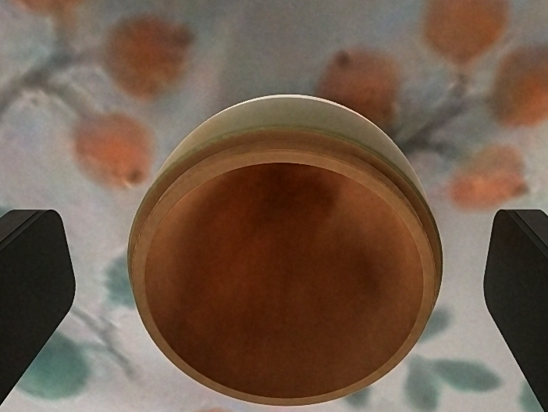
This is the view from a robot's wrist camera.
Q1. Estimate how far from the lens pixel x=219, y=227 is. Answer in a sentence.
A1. The depth is 111 millimetres.

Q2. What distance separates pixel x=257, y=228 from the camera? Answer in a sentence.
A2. The depth is 121 millimetres.

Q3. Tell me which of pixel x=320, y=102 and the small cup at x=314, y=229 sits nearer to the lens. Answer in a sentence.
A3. Pixel x=320, y=102 is the nearer one.

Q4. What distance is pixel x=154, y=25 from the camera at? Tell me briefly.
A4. Looks like 117 millimetres.

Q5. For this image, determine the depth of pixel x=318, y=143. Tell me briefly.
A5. 73 millimetres from the camera.

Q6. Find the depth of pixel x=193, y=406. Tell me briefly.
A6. 169 millimetres.

